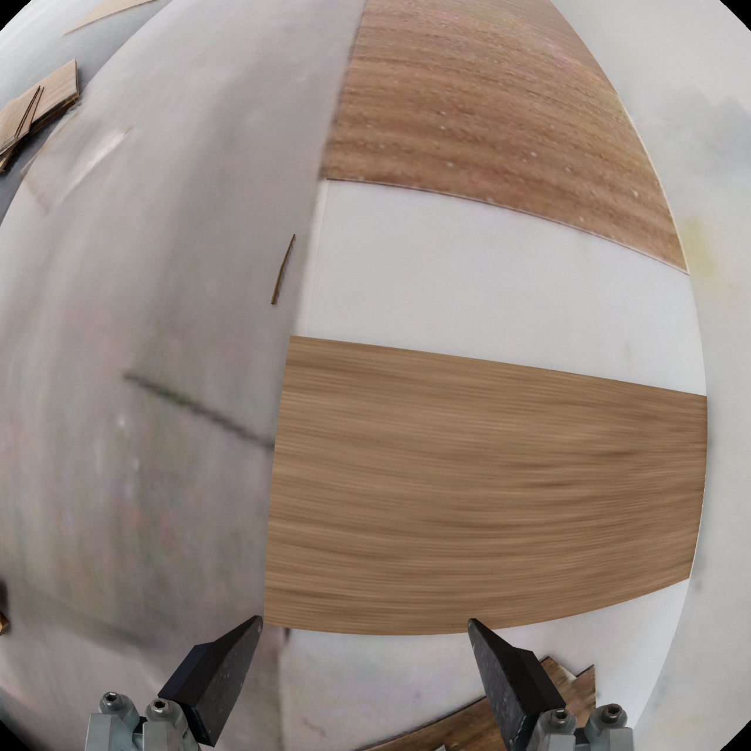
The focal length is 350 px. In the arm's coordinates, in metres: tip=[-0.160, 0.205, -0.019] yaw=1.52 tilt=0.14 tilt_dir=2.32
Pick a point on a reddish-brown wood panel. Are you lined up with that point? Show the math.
Reddish-brown wood panel: pixel (496, 125)
Spot straight below the gripper: (358, 580)
Offset right in the picture ≈ 0.106 m
Offset up in the picture ≈ 0.309 m
Picture right, in the arm's axes = (cos(yaw), sin(yaw)) = (cos(1.52), sin(1.52)) = (0.051, 0.999)
Picture up, in the arm's axes = (-sin(yaw), cos(yaw)) = (-0.999, 0.051)
Move = offset right · picture right + offset up · picture up = 0.106 · (0.051, 0.999) + 0.309 · (-0.999, 0.051) = (-0.303, 0.122) m
New position = tip + move = (-0.160, 0.205) + (-0.303, 0.122) = (-0.463, 0.327) m
Length of the move = √((-0.303)² + 0.122²) = 0.327 m
Lined up (within 0.02 m)? 0.327 ≥ 0.02, so no
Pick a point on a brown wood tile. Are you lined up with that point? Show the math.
Brown wood tile: pixel (602, 480)
Spot straight below the gripper: (358, 580)
Offset right in the picture ≈ 0.149 m
Offset up in the picture ≈ 0.042 m
Picture right, in the arm's axes = (cos(yaw), sin(yaw)) = (cos(1.52), sin(1.52)) = (0.051, 0.999)
Picture up, in the arm's axes = (-sin(yaw), cos(yaw)) = (-0.999, 0.051)
Move = offset right · picture right + offset up · picture up = 0.149 · (0.051, 0.999) + 0.042 · (-0.999, 0.051) = (-0.034, 0.151) m
New position = tip + move = (-0.160, 0.205) + (-0.034, 0.151) = (-0.194, 0.356) m
Length of the move = √((-0.034)² + 0.151²) = 0.155 m
Lined up (within 0.02 m)? 0.155 ≥ 0.02, so no
